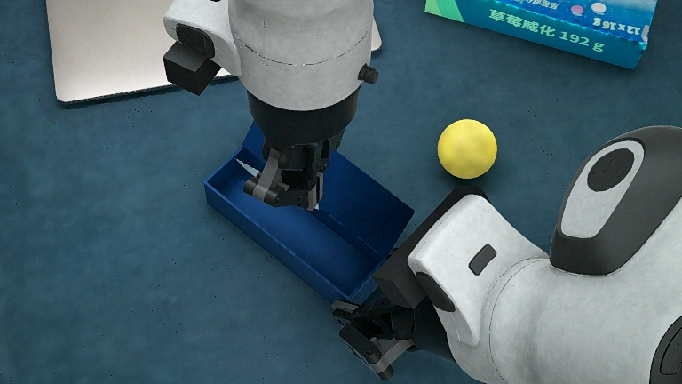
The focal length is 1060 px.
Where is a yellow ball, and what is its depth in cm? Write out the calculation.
Location: (473, 159)
Opposite edges: (446, 128), (487, 169)
Size in the image = sqrt((487 - 446)^2 + (169 - 128)^2) = 58 px
Physical size: about 5.0 cm
Depth = focal length * physical size / size in the image = 1060 * 5.0 / 58 = 91.4 cm
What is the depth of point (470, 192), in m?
0.705
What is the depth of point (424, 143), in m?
0.955
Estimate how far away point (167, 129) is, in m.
0.957
